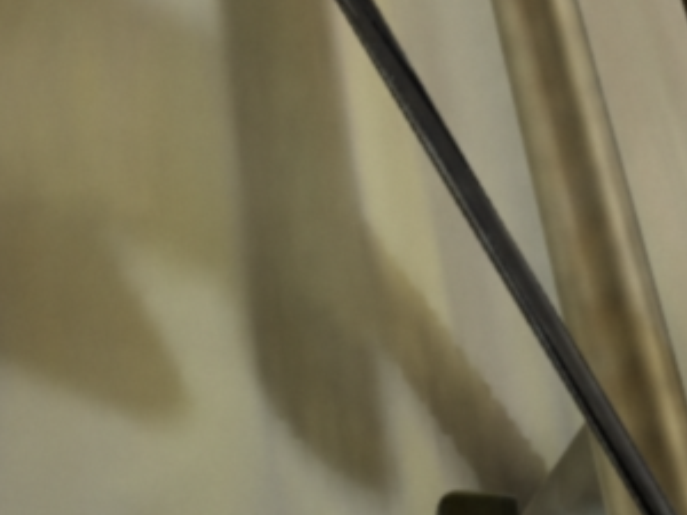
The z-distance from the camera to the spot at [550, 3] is 21.6 centimetres.
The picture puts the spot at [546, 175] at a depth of 20.3 centimetres.
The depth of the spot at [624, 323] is 18.7 centimetres.
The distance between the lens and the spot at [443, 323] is 22.2 centimetres.
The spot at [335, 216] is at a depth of 22.8 centimetres.
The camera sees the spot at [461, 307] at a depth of 22.4 centimetres.
